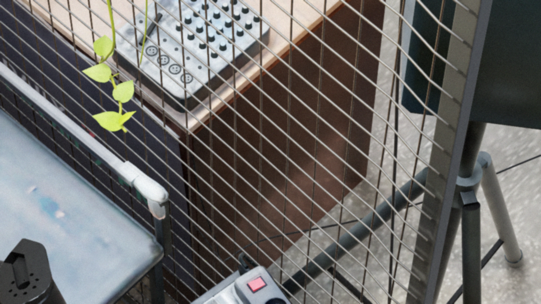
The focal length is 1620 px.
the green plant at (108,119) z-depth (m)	2.12
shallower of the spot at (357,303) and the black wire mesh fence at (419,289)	black wire mesh fence at (419,289)
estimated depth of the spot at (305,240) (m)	3.52
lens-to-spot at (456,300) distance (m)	3.45
